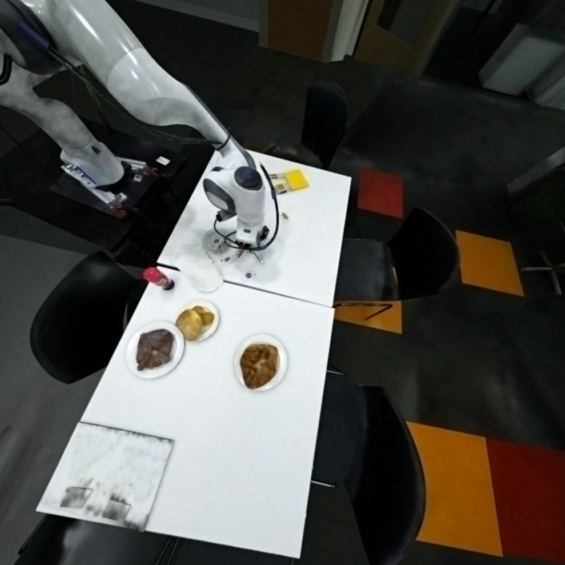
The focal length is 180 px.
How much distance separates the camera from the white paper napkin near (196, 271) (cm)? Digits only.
74.5

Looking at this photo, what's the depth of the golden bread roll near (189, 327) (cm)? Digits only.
60.6

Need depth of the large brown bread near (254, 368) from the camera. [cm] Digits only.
56.5

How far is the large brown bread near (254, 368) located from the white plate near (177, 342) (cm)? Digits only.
30.5

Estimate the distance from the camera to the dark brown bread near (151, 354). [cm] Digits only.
59.7

